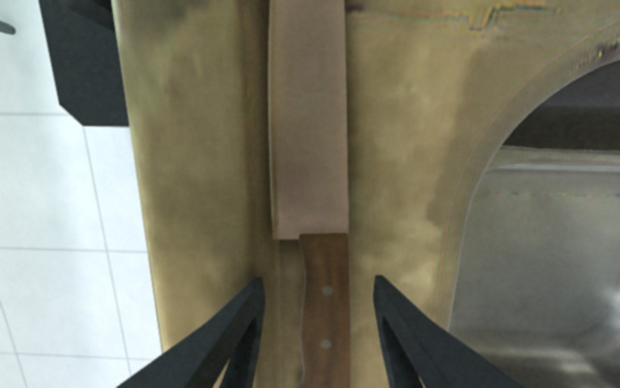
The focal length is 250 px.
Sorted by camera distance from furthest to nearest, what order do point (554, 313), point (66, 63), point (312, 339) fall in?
point (66, 63) > point (554, 313) > point (312, 339)

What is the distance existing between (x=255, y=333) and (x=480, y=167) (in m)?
0.12

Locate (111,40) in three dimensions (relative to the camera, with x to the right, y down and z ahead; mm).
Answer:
(-564, -437, 702)

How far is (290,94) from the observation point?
9.4 centimetres

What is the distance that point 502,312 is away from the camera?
0.31 meters

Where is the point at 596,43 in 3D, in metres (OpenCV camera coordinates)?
(0.110, -0.058, 0.095)

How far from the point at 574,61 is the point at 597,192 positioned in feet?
0.93

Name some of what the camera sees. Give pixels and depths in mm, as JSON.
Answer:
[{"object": "knife", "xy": [312, 99], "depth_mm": 94}]

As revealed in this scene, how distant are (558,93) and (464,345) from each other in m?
0.23

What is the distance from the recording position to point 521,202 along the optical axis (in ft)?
0.92

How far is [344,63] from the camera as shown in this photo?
91 millimetres

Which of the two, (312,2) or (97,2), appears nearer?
(312,2)

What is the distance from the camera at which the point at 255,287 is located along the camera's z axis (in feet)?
0.30

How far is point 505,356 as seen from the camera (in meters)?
0.29

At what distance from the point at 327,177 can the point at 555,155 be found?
7.45 inches

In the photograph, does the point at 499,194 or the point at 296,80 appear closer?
the point at 296,80

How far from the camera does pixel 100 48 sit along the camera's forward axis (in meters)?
0.71

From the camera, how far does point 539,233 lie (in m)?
0.29
